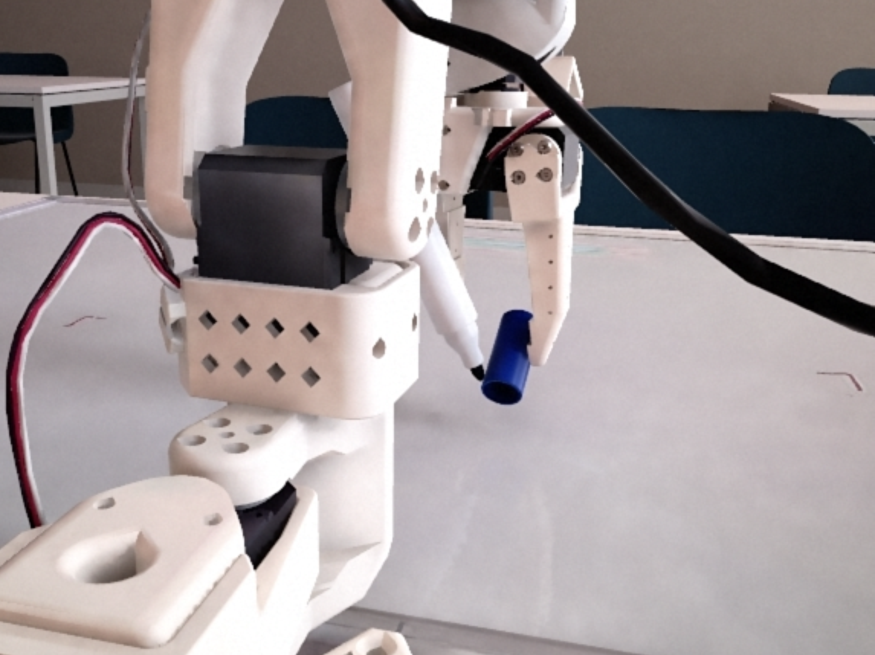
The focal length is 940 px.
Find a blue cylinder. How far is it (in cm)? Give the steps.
Pixel: (509, 364)
Endpoints: (498, 403), (523, 310)
Size in pixels = √((523 − 498)² + (403 − 310)²) = 96 px
Actual size ≈ 4.0 cm
Depth = focal length × actual size / size in pixels = 940 × 4.0 / 96 = 39.2 cm
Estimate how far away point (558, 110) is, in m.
0.126
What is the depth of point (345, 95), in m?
0.340
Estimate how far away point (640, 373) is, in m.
0.447
